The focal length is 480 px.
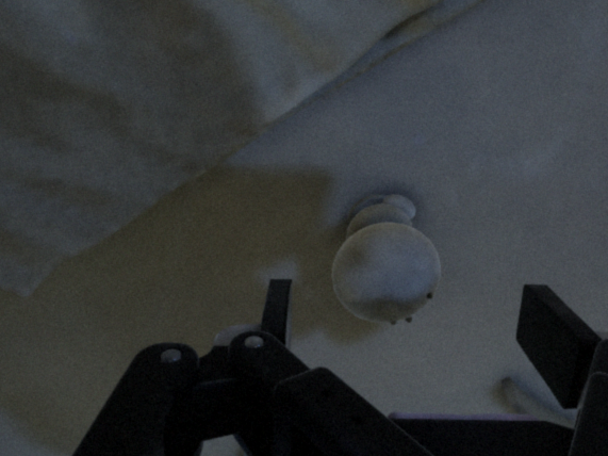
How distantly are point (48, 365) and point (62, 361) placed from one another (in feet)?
0.04

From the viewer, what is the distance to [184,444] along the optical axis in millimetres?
112

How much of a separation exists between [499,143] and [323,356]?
17.3 centimetres

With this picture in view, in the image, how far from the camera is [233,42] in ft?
0.44

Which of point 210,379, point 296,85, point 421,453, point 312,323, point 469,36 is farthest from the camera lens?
point 312,323

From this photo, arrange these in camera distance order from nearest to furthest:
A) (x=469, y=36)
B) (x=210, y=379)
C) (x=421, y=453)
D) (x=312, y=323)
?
(x=421, y=453) < (x=210, y=379) < (x=469, y=36) < (x=312, y=323)

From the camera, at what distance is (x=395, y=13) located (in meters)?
0.13

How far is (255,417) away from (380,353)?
0.685 feet

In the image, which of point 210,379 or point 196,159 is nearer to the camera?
point 210,379

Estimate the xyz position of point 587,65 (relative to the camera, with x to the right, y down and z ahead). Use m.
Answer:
(0.121, -0.069, 0.202)

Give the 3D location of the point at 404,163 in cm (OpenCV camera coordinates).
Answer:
(4.9, -3.1, 23.2)

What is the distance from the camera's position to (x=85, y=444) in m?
0.08

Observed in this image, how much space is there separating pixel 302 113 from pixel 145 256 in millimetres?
122

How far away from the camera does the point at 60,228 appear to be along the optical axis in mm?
166

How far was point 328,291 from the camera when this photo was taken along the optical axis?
28.2 centimetres

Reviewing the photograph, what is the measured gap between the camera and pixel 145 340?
1.021 ft

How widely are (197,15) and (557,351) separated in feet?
0.44

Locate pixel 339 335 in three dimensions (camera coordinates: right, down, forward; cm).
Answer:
(2.3, 6.8, 30.2)

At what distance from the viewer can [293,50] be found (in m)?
0.14

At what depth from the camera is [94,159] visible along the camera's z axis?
0.499 ft

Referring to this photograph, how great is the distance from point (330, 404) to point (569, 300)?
0.806 feet

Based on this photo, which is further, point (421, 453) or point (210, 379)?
point (210, 379)
